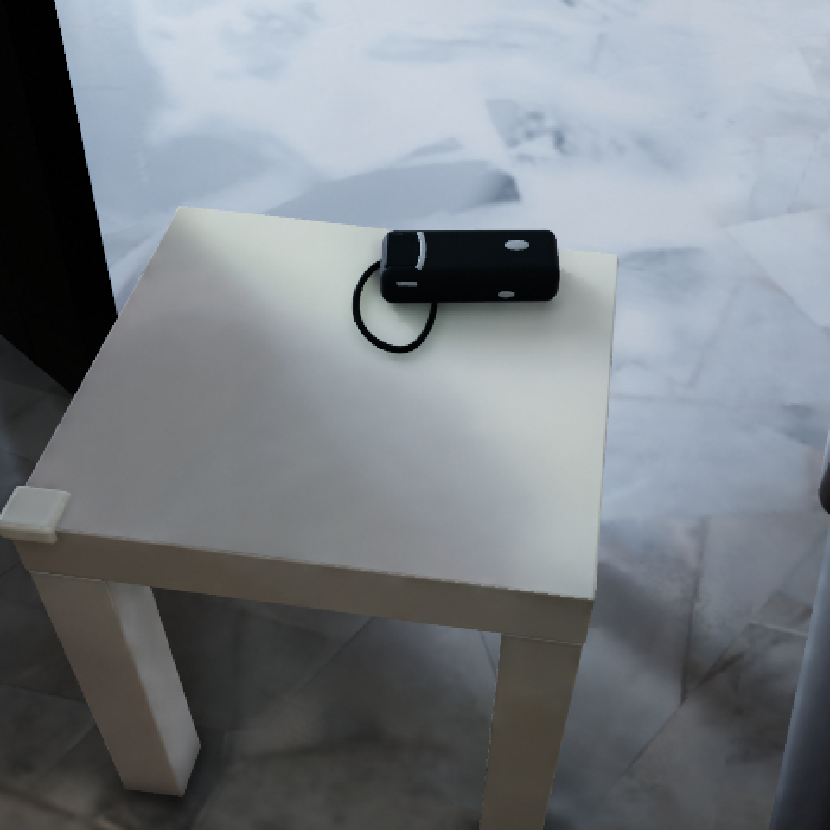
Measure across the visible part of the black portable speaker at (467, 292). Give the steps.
Physical size ≈ 14.3 cm
Endpoints: (354, 292), (558, 292)
Size in pixels = 558 − 354 = 204 px
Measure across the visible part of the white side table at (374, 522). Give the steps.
Physical size ≈ 34.0 cm
Endpoints: (26, 484), (598, 547)
Size in pixels = √((598 − 26)² + (547 − 484)²) = 575 px
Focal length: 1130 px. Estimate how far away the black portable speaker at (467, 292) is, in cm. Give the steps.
Distance = focal length × physical size ÷ size in pixels = 1130 × 14.3 ÷ 204 = 79.2 cm
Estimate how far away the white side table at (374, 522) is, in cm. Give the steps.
Distance = focal length × physical size ÷ size in pixels = 1130 × 34.0 ÷ 575 = 66.8 cm
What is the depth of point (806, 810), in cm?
47.5
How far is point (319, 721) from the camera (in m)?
0.956
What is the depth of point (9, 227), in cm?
108.7
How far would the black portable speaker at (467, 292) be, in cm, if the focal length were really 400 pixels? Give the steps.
Distance = focal length × physical size ÷ size in pixels = 400 × 14.3 ÷ 204 = 28.0 cm
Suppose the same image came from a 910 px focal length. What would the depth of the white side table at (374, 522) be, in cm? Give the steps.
Distance = focal length × physical size ÷ size in pixels = 910 × 34.0 ÷ 575 = 53.8 cm
